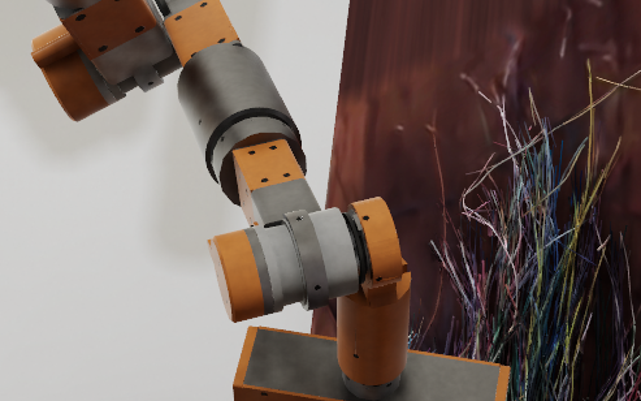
is the spot at (148, 14) more distant from the lens than the spot at (308, 271)
Answer yes or no.
=> Yes
depth from camera for the spot at (373, 206)
=> 0.874 m
Say the depth of the spot at (200, 27).
=> 1.060 m
Camera-to-spot at (507, 287) range?
=> 1.172 m
Quick sanity check: the spot at (267, 298) more than 1 m out from the camera? Answer yes or no.
=> No
What's the camera's distance to the spot at (406, 330)?
=> 0.936 m
